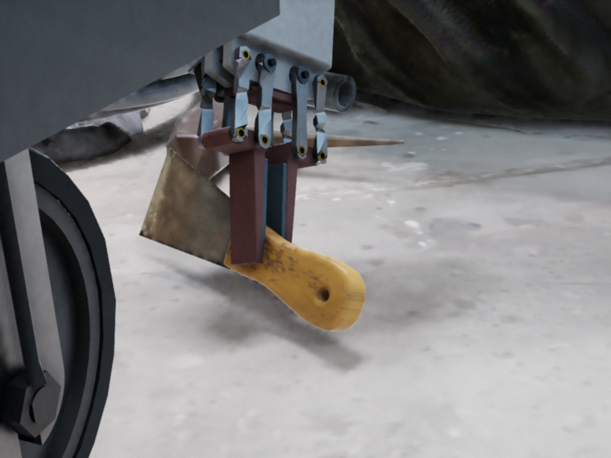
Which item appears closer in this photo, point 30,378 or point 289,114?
point 30,378

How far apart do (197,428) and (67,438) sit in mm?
95

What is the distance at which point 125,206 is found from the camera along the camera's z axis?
0.693m

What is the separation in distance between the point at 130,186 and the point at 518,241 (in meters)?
0.295

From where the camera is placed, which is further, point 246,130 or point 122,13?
point 246,130

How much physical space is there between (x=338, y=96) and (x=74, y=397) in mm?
539

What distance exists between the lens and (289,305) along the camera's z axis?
1.697 feet

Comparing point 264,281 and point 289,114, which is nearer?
point 264,281

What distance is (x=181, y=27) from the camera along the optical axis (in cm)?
25.2

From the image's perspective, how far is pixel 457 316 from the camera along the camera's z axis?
534 millimetres

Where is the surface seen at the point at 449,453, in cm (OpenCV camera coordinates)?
(6.4, 10.0, 42.5)

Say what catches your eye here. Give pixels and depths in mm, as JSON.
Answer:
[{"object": "metal scraper", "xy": [335, 294], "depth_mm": 495}]

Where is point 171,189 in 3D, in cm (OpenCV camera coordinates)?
(-8.5, -2.5, 60.6)

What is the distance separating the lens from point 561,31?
74.6cm

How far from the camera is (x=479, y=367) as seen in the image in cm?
48.7

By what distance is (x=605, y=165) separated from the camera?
2.413ft

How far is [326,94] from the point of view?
862mm

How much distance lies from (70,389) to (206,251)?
0.215 m
